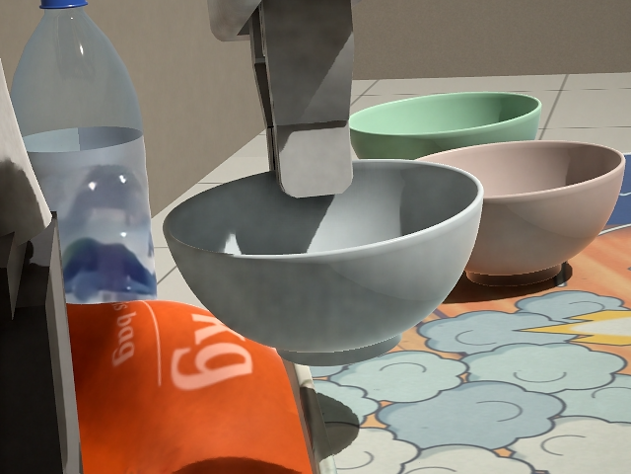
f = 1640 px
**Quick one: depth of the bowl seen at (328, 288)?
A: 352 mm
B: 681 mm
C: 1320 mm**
A

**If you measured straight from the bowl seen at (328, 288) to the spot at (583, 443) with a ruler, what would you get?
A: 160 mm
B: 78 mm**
B

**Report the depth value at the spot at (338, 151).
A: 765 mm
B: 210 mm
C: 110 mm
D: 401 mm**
D

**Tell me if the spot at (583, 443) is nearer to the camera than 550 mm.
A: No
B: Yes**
B

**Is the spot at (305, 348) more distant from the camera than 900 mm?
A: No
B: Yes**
A

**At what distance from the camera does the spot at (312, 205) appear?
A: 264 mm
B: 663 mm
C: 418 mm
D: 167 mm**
C

